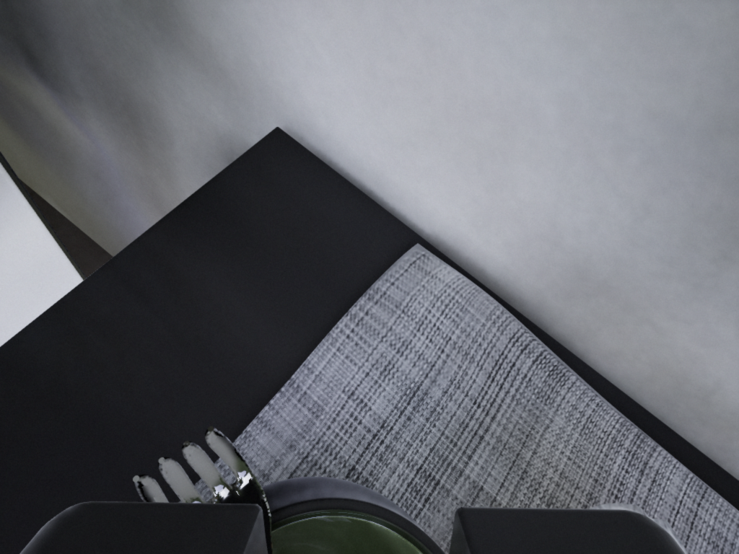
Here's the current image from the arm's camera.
**Question:** is the fork seen at (250,493) closer than 0.09 m to the camera
(A) No
(B) Yes
**Answer:** (A)

**Question:** the camera and point (255,497) less than 0.1 m apart?
(A) No
(B) Yes
**Answer:** (A)

**Question:** Which one is deeper in the image, point (81,402) or point (596,376)?
(A) point (596,376)
(B) point (81,402)
**Answer:** (A)

**Question:** What's the as-the-crow-flies distance from the fork seen at (250,493) to point (47,321)?
(A) 0.182 m
(B) 0.300 m
(C) 0.494 m
**Answer:** (A)

**Question:** What's the distance from my viewpoint to point (47,321)?
(A) 0.165 m
(B) 0.247 m
(C) 0.111 m
**Answer:** (B)

**Question:** How far does point (462,441) lie from the point of view of this shot?
(A) 0.122 m
(B) 0.266 m
**Answer:** (B)

**Question:** In the actual world, point (732,490) is how far from point (81,402)?
(A) 0.553 m
(B) 0.362 m
(C) 0.237 m
**Answer:** (B)

